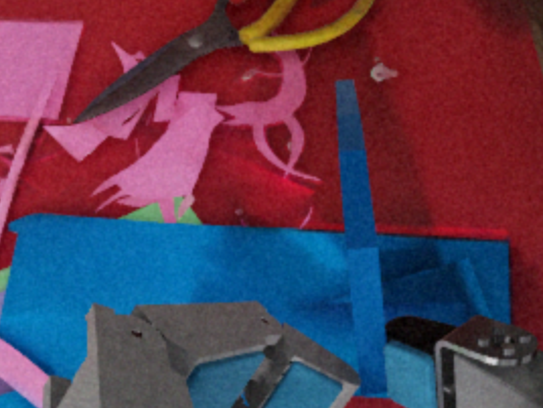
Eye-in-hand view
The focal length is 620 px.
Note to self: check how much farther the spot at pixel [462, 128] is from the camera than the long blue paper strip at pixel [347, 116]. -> It's 78mm farther away.
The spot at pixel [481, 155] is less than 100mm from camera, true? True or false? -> False.
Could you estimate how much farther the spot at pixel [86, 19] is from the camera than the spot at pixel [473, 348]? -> by 224mm
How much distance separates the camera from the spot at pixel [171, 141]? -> 359mm, roughly.
